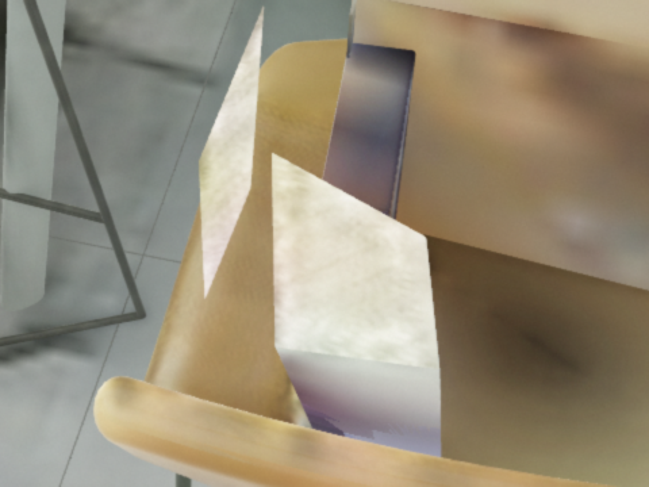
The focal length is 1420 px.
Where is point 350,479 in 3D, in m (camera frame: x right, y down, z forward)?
(0.014, 0.122, 0.733)

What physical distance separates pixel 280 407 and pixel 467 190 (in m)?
0.212

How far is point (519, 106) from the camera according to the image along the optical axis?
96.2 cm

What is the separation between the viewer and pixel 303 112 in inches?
46.45

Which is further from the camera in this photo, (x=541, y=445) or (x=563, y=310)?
(x=563, y=310)

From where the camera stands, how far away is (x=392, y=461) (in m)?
0.736

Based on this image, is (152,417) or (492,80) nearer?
(152,417)

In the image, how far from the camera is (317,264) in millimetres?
808

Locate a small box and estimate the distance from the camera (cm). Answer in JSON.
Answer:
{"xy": [358, 256], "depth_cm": 81.2}

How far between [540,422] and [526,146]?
201mm

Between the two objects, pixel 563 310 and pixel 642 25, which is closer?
pixel 642 25

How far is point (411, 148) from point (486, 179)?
2.33 inches

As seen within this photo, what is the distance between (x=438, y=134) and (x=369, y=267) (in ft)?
0.753

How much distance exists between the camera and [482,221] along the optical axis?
1079 millimetres

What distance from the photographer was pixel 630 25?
86.2 cm

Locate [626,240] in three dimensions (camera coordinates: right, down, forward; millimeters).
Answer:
(222, -2, 1046)

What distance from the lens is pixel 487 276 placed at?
110.5 centimetres

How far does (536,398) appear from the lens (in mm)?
1042
